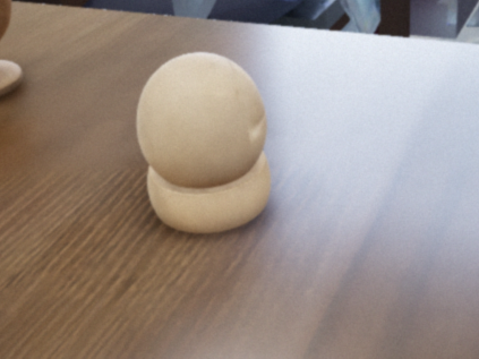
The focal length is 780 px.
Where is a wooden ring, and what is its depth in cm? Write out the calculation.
Location: (170, 208)
Endpoints: (151, 203), (270, 187)
Size in the image = √((270 - 151)² + (203 - 187)²) = 120 px
Actual size ≈ 4.0 cm
Distance = focal length × actual size / size in the image = 780 × 4.0 / 120 = 26.0 cm
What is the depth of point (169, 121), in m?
0.239
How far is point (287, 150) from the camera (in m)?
0.302
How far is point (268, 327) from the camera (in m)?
0.218
